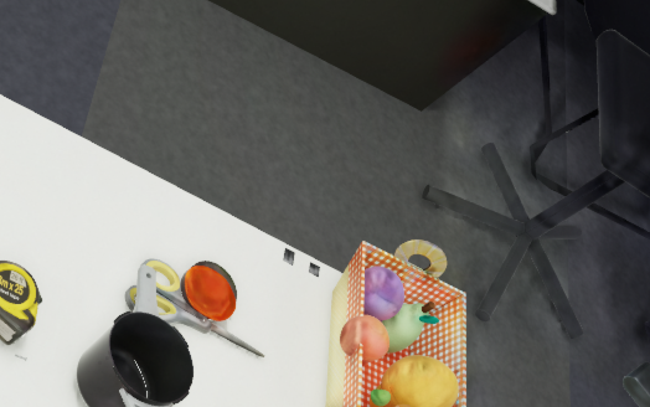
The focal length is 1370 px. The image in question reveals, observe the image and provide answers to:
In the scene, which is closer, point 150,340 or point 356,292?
point 150,340

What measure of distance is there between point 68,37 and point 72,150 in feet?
4.104

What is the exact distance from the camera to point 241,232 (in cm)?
183.5

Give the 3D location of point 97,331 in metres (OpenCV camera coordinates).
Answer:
(-0.267, 0.151, 1.610)

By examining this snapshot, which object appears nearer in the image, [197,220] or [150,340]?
[150,340]

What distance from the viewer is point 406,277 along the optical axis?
6.154 feet

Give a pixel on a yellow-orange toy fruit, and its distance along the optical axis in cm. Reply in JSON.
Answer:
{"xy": [418, 381], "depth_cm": 172.7}

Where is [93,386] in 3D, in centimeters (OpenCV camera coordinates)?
(-25.6, 20.2, 151.6)

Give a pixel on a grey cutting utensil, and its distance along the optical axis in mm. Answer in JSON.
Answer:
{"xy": [181, 315], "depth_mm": 1688}

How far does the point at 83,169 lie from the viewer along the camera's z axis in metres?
1.716

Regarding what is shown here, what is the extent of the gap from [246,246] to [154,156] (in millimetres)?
1118

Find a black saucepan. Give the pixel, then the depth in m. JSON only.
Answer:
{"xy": [120, 386], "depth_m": 1.491}

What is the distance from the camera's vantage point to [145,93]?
9.776 feet

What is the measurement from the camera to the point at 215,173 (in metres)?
2.996

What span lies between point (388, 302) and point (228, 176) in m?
1.271

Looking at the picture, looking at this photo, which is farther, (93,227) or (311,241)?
(311,241)

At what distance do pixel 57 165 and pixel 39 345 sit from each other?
0.251 metres

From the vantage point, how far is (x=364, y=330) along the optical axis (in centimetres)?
173.4

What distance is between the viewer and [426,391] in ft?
5.666

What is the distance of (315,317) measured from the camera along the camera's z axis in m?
1.847
